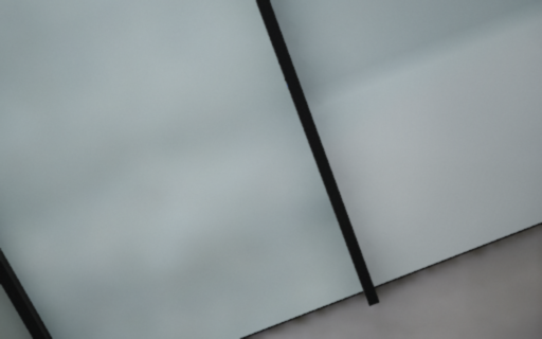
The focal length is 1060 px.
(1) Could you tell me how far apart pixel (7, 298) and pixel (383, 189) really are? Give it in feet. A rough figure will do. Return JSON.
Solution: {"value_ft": 3}
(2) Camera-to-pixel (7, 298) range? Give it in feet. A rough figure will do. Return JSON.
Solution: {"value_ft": 9}
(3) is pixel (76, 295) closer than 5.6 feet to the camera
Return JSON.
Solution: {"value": false}
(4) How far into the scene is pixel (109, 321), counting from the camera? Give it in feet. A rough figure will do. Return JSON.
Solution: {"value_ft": 9}
